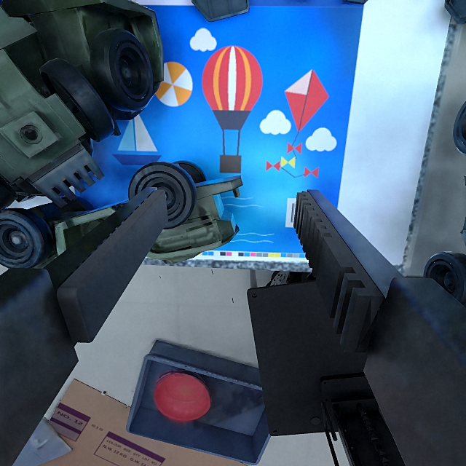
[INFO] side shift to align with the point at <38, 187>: 10.7 cm to the left
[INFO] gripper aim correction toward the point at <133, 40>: 6.5 cm to the left and 6.6 cm up
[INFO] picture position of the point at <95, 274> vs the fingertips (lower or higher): lower
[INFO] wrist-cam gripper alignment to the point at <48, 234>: 13.5 cm to the left and 5.3 cm down
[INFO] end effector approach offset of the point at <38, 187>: 5.3 cm
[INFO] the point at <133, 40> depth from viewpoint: 16.8 cm
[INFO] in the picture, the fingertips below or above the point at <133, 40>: below
